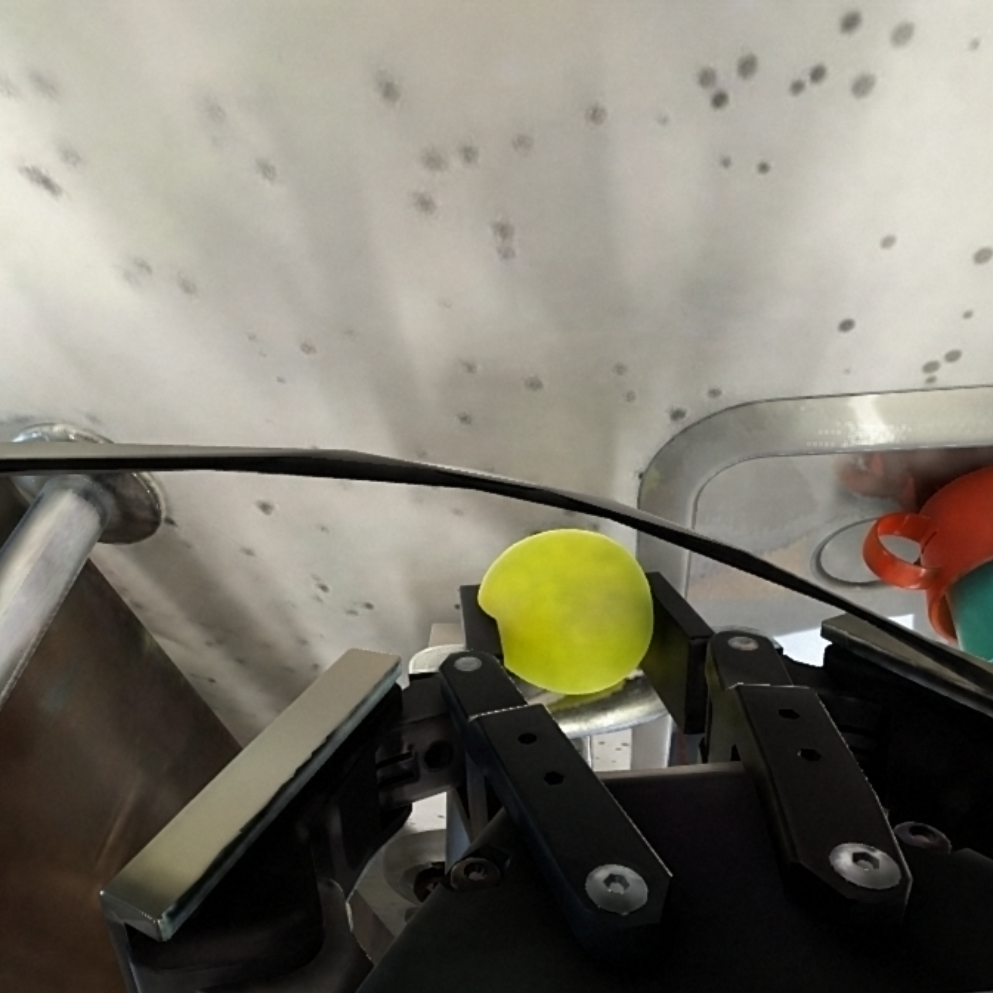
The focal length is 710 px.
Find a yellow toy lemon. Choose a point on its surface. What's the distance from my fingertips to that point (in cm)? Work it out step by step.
Where the fingertips would meet: pixel (559, 608), depth: about 17.2 cm
Yellow toy lemon: pixel (581, 618), depth: about 13.9 cm
Ahead = object depth - fingertip depth = 13.9 - 17.2 = -3.3 cm
Right of the fingertips: about -0.1 cm
Down from the fingertips: about 0.0 cm
Distance = sqrt(ahead^2 + right^2 + down^2) = sqrt((-3.3)^2 + (-0.1)^2 + 0.0^2) = 3.3 cm
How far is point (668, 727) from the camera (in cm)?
26.1
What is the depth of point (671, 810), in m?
0.089
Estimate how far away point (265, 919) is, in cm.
7.8
